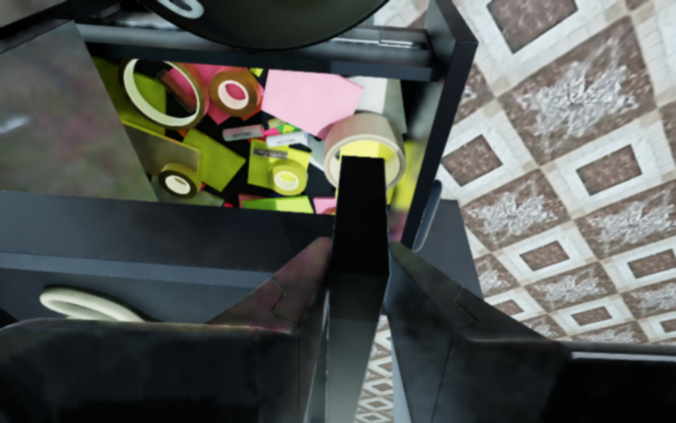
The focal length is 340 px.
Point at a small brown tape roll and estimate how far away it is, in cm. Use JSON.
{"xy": [251, 88], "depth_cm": 35.9}
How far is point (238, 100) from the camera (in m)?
0.39
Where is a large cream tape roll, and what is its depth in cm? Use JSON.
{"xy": [384, 127], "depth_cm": 35.0}
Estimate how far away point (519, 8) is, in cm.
48.3
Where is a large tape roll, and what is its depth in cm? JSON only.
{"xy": [182, 67], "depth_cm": 34.9}
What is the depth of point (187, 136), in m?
0.42
